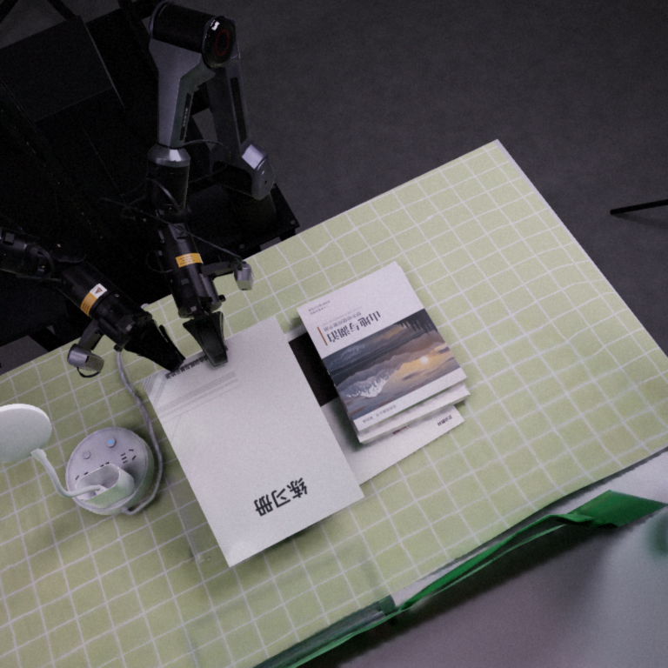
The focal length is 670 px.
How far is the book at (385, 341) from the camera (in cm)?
108.4
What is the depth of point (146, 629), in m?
0.964
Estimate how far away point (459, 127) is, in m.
2.236
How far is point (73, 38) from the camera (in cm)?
147.9
